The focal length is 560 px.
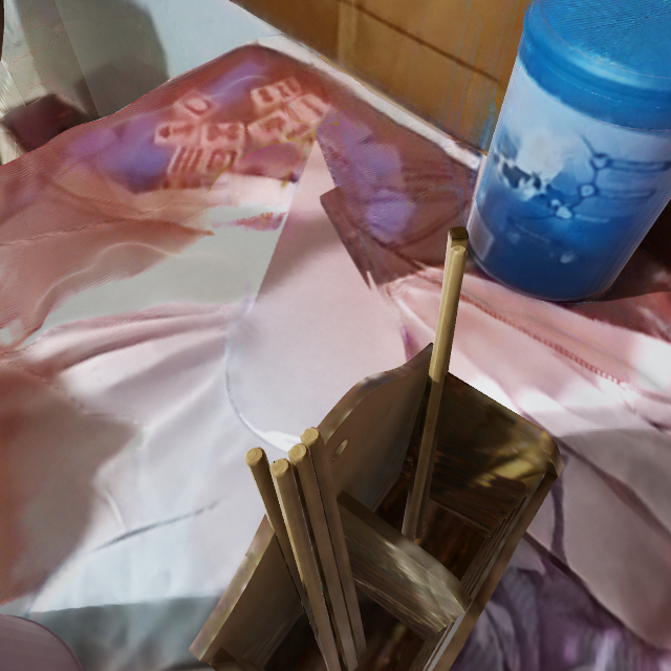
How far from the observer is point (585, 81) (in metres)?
0.290

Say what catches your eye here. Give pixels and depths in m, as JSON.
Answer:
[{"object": "wooden chopstick", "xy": [410, 518], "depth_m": 0.278}, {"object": "blue canister", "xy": [557, 172], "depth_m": 0.334}]

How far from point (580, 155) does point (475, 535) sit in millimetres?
225

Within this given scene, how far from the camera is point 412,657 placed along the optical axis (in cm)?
29.2

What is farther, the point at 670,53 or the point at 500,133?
the point at 500,133

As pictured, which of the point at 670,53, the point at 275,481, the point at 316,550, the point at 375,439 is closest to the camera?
the point at 275,481

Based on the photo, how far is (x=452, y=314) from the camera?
0.624 feet

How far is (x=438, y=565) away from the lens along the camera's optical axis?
0.653ft

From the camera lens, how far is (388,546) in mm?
209

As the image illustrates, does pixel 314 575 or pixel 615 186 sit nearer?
pixel 314 575

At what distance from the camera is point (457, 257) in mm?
175

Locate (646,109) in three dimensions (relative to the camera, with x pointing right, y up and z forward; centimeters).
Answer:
(15.9, 11.6, 28.8)

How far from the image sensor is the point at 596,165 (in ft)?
1.046

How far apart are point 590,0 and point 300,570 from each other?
339 mm

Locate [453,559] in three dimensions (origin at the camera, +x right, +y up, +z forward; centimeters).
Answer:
(6.7, -12.7, 31.9)

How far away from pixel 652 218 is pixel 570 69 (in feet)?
0.412

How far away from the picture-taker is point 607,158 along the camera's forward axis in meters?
0.313

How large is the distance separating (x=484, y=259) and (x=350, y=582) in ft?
0.940
